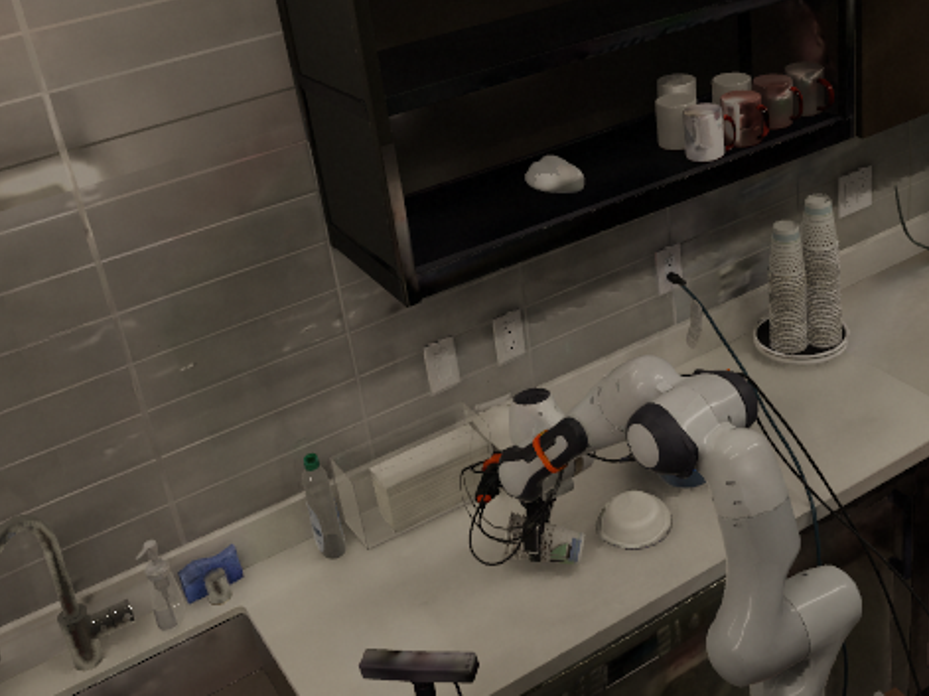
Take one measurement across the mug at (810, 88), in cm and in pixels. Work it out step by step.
Physical size ≈ 11.1 cm
Edges: (800, 63), (821, 112)
Size in the image = √((821 - 800)² + (112 - 63)²) = 53 px
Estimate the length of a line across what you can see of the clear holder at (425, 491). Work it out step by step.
Physical size ≈ 33.4 cm
Edges: (339, 507), (490, 442)
Size in the image = √((490 - 339)² + (507 - 442)²) = 164 px
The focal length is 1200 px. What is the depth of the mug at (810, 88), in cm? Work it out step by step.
Depth = focal length × physical size / size in the image = 1200 × 11.1 / 53 = 251.3 cm
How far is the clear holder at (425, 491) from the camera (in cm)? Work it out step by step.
Depth = focal length × physical size / size in the image = 1200 × 33.4 / 164 = 244.4 cm
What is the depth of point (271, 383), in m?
2.32
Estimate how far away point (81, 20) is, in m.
1.93
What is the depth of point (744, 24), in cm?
268.2
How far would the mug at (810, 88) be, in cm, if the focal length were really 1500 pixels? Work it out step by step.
Depth = focal length × physical size / size in the image = 1500 × 11.1 / 53 = 314.2 cm
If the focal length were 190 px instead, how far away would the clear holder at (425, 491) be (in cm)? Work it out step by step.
Depth = focal length × physical size / size in the image = 190 × 33.4 / 164 = 38.7 cm
